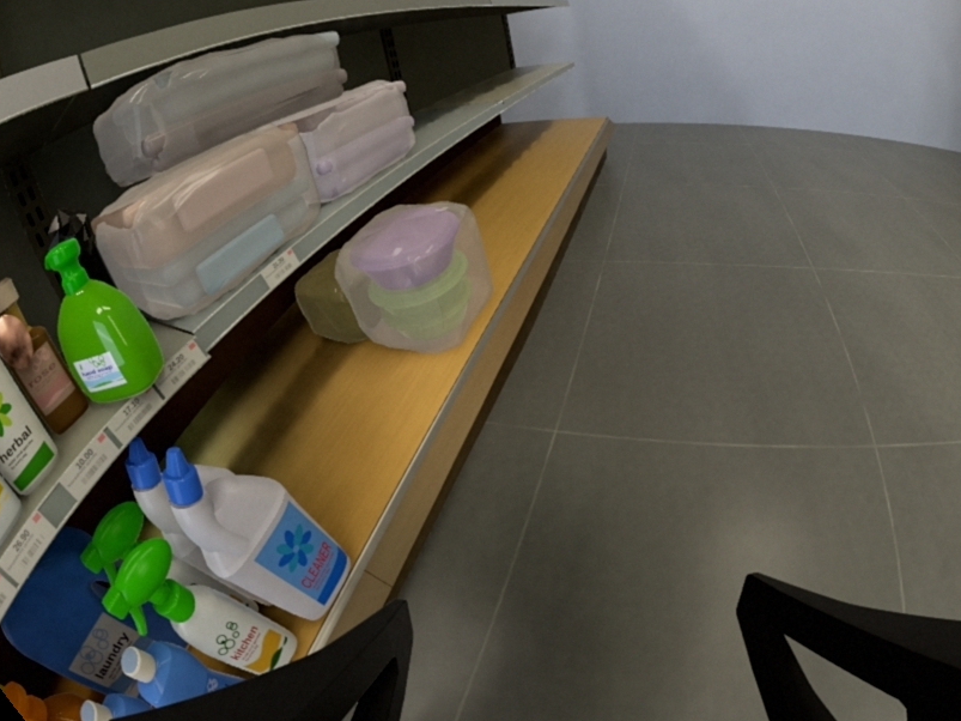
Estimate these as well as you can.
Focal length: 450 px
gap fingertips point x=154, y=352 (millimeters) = 382
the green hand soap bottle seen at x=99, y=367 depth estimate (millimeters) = 246
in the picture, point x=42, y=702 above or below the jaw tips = below
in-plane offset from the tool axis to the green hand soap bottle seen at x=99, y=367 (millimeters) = 360 left; 7 up
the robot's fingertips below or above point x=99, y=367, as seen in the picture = below
